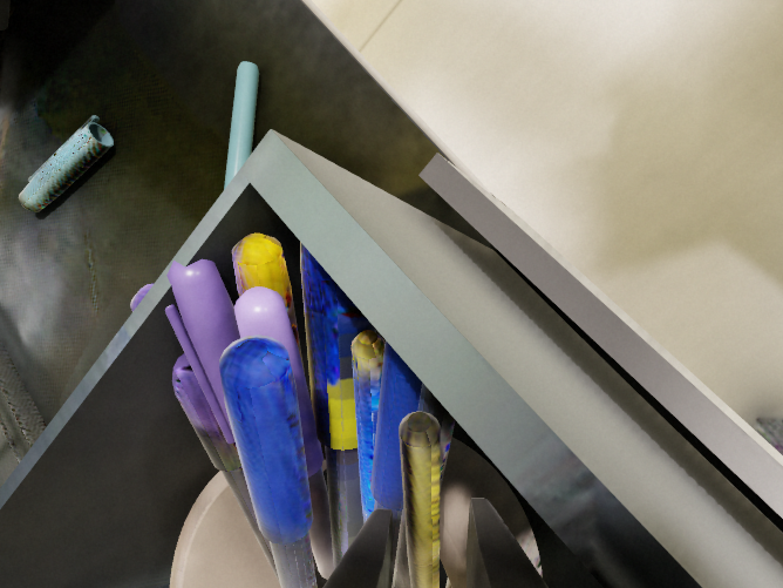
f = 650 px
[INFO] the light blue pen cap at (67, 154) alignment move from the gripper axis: left 14.6 cm, then up 2.5 cm
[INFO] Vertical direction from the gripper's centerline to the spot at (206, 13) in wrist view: up
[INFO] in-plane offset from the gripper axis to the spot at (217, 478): left 5.4 cm, then down 2.6 cm
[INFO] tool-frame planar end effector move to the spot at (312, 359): left 2.1 cm, then up 2.6 cm
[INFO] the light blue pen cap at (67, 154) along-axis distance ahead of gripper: 17.2 cm
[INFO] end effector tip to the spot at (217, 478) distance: 7.3 cm
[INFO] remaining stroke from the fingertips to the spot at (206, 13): 18.7 cm
